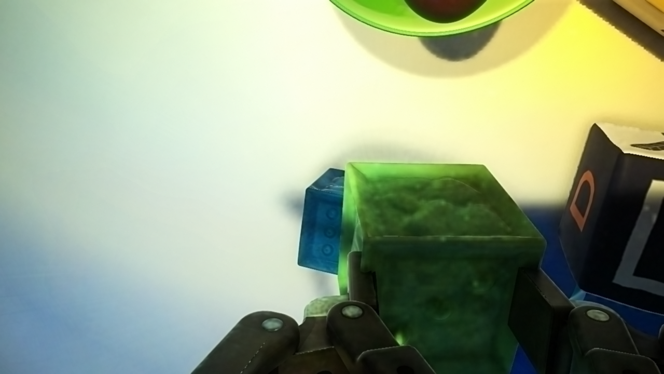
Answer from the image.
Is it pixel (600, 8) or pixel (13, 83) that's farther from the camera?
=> Pixel (13, 83).
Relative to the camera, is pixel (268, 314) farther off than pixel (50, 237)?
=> no
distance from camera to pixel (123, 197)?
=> Depth: 42.8 cm.
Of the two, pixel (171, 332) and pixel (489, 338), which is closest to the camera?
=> That's pixel (489, 338).
